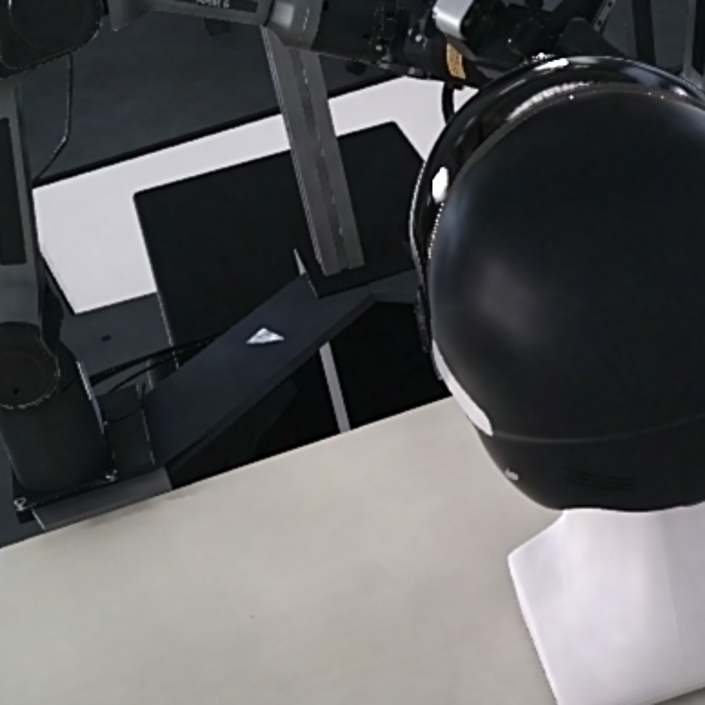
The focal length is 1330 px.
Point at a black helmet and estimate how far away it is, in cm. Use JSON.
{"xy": [536, 237], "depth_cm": 65.3}
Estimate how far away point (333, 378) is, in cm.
137.0
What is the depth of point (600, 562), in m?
0.80
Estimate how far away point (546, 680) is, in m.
0.86
